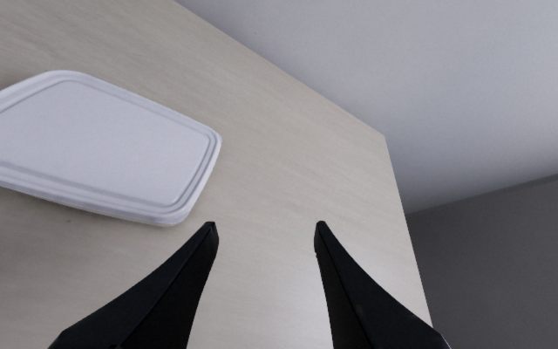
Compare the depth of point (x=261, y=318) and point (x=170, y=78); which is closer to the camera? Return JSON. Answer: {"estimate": "point (x=261, y=318)"}
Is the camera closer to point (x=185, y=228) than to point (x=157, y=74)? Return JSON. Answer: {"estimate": true}
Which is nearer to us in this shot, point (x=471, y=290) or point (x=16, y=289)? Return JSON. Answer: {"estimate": "point (x=16, y=289)"}
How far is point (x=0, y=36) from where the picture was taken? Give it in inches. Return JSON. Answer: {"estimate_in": 8.8}
